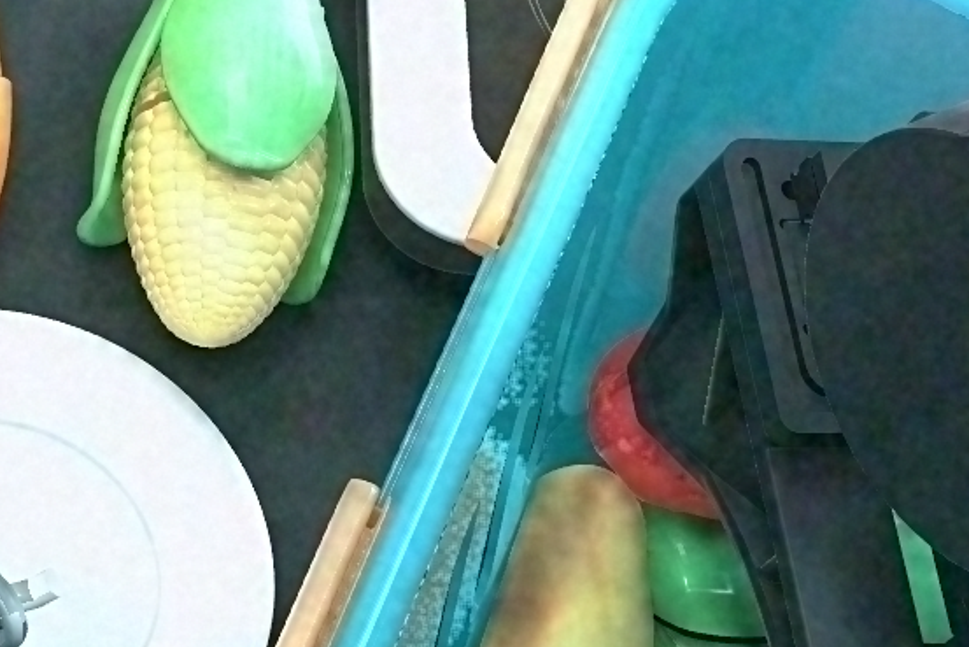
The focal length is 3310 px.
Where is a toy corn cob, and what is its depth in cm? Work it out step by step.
Location: (261, 99)
Endpoints: (161, 56), (334, 56)
Apparent size = 334 - 161 = 173 px
Actual size ~ 3.4 cm
Distance from the camera = focal length * actual size / apparent size = 3310 * 3.4 / 173 = 65.1 cm
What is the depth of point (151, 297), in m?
0.615
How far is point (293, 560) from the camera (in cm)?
61.7
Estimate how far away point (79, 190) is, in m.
0.644
